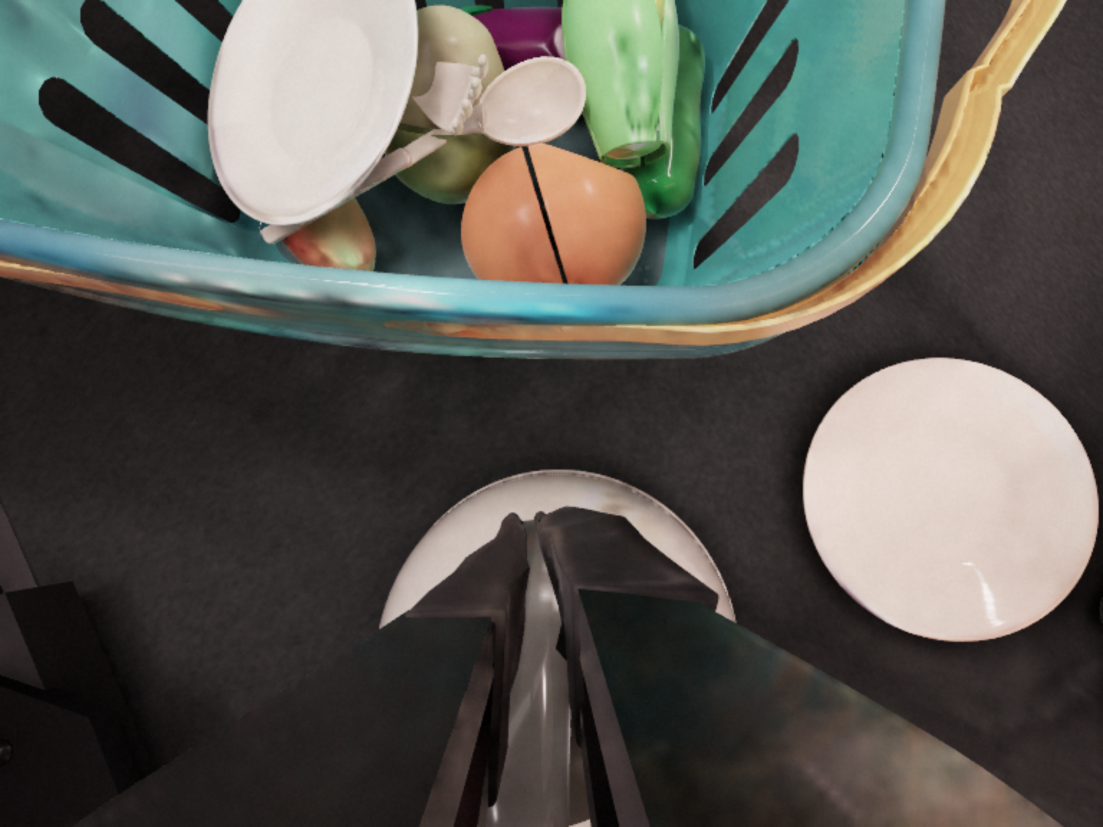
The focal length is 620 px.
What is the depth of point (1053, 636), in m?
0.22
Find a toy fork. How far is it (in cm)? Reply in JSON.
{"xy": [448, 81], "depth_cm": 19.9}
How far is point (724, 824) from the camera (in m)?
0.03
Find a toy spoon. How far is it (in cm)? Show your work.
Position in the image: (539, 94)
Endpoints: (484, 90), (581, 111)
Size in pixels = sqrt((581 - 484)^2 + (111 - 90)^2) = 99 px
True size ≈ 3.4 cm
Distance = focal length * true size / size in pixels = 620 * 3.4 / 99 = 21.3 cm
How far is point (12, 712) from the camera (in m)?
0.20
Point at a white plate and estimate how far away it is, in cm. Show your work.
Position in the image: (978, 531)
Endpoints: (852, 598), (1048, 402)
Size in pixels = sqrt((1048 - 852)^2 + (598 - 402)^2) = 277 px
True size ≈ 9.8 cm
Distance = focal length * true size / size in pixels = 620 * 9.8 / 277 = 21.9 cm
